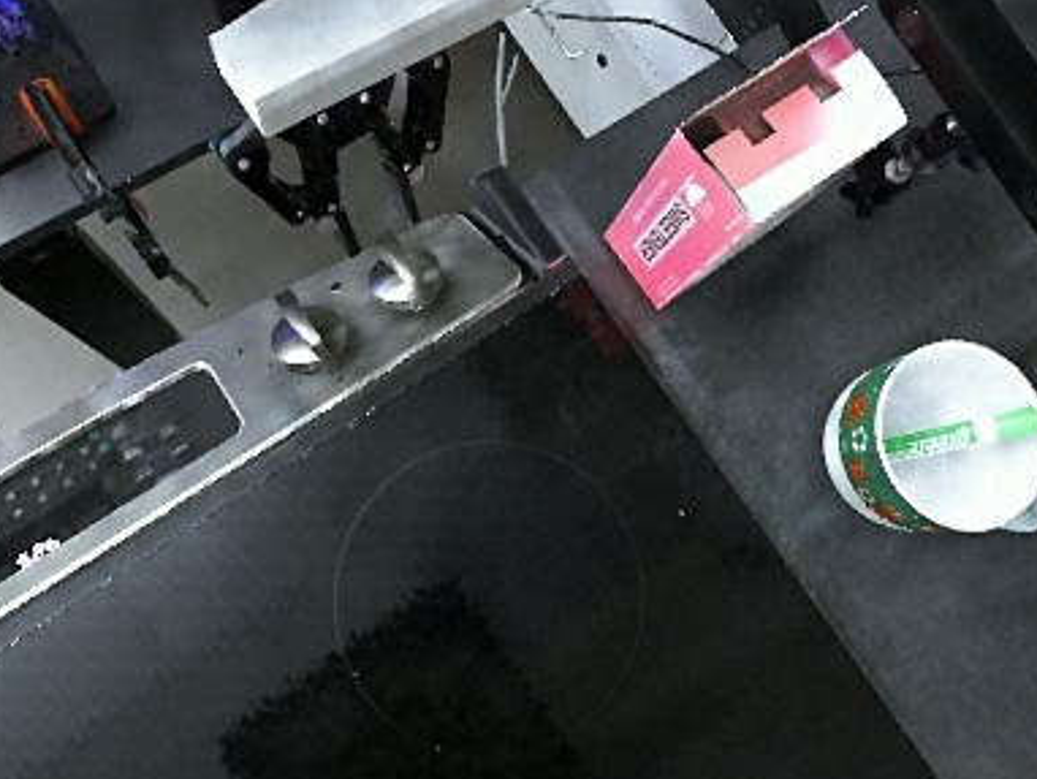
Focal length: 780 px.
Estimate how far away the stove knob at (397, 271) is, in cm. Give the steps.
True size ≈ 5.1 cm
Endpoints: (371, 267), (442, 278)
Size in the image = √((442 - 371)² + (278 - 267)²) = 72 px
Depth = focal length · true size / size in the image = 780 · 5.1 / 72 = 55.2 cm
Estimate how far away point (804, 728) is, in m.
0.535
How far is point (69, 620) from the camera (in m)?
0.476
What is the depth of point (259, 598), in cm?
49.4
